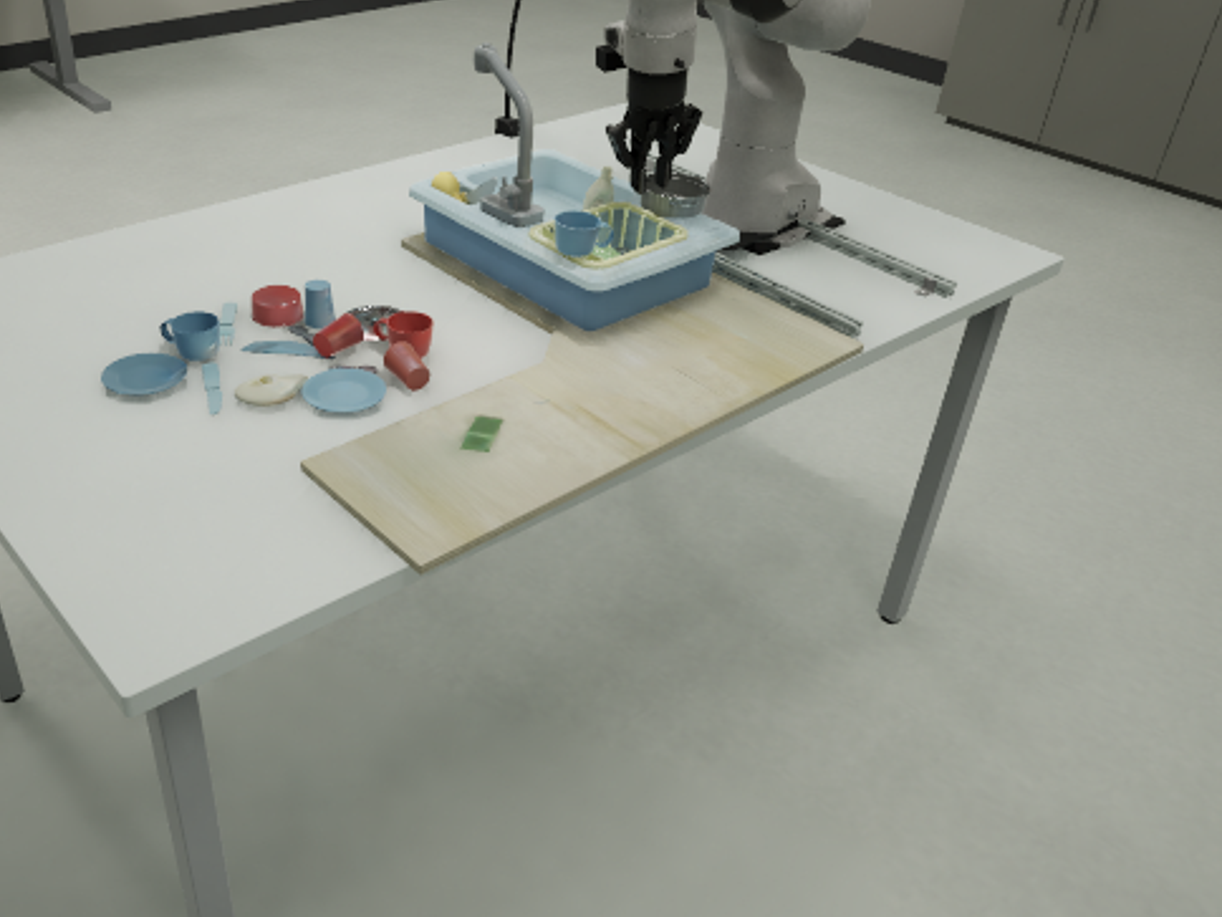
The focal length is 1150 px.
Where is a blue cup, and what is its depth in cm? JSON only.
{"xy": [571, 233], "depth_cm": 140.4}
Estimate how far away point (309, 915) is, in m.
1.63
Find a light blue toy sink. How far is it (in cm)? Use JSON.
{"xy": [483, 246], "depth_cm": 157.1}
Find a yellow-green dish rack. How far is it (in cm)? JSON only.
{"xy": [541, 233], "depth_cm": 150.7}
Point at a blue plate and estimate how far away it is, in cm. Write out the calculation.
Location: (369, 387)
Edges: (300, 390), (385, 390)
Size in pixels = 385 − 300 = 85 px
Physical size ≈ 10.0 cm
Depth = focal length × physical size / size in pixels = 1150 × 10.0 / 85 = 135.3 cm
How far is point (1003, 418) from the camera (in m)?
2.75
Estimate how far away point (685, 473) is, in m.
2.54
